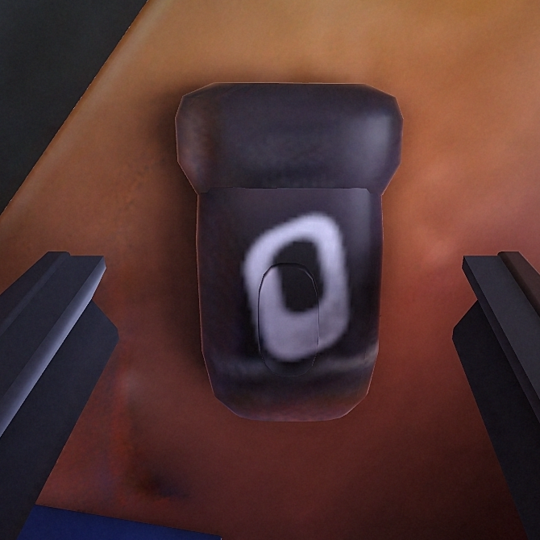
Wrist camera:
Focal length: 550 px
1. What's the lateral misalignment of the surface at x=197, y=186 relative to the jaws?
0.8 inches left, roughly.
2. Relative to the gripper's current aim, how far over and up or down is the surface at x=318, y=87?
You'd go 0.3 inches right and 1.6 inches up.
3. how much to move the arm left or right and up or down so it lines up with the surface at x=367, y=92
Approximately 0.7 inches right and 1.6 inches up.
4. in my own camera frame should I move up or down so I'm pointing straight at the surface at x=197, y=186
Move up in the image.
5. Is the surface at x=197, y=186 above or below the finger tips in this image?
The surface at x=197, y=186 appears above the finger tips in the image.
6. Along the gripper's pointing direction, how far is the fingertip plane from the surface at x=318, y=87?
The surface at x=318, y=87: 0.4 inches.
